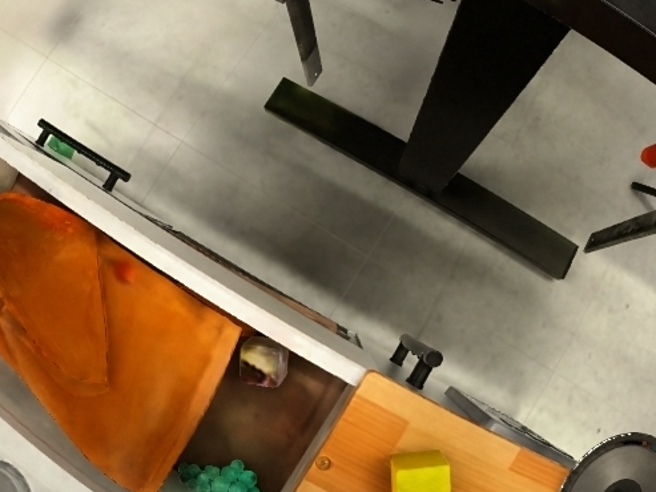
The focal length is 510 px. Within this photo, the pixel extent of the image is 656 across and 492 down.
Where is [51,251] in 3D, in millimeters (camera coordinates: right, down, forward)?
(-195, 5, 320)

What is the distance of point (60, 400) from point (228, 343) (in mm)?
120

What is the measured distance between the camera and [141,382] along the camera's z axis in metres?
0.298

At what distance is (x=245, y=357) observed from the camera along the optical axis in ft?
1.107

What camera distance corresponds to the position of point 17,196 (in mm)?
352

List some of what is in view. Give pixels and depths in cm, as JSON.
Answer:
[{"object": "orange cloth", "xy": [91, 302], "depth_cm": 30.9}, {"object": "yellow block", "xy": [419, 472], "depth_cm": 24.3}]

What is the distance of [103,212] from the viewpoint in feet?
1.007

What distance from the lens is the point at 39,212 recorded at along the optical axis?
34.0cm

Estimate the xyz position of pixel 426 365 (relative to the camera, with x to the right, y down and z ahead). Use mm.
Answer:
(87, 106, 435)

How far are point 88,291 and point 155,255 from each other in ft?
0.190

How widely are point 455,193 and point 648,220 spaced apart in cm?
56.9

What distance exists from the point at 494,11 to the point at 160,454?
384mm

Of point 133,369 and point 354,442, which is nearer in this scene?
point 354,442

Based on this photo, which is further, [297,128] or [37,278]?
[297,128]

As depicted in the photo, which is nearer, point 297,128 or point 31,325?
point 31,325

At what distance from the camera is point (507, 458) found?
0.891ft

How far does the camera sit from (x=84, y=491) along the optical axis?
275 mm

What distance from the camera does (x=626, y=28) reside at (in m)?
0.164
